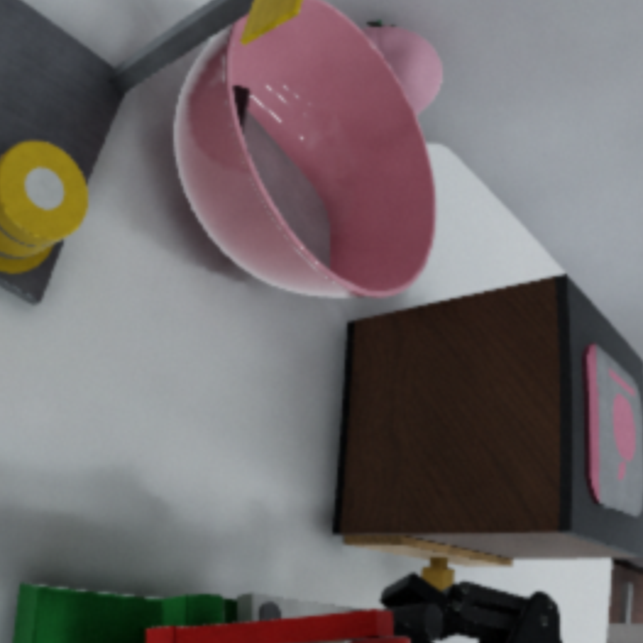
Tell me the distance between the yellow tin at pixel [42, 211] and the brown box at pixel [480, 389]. About 8.6in apart.
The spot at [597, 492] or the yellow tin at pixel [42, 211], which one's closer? That's the yellow tin at pixel [42, 211].
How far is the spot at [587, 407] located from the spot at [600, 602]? They're about 19.1in apart.
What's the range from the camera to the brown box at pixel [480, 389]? About 14.0in from the camera.
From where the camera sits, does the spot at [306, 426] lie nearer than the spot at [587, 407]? no
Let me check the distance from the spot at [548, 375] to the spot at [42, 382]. 8.7in
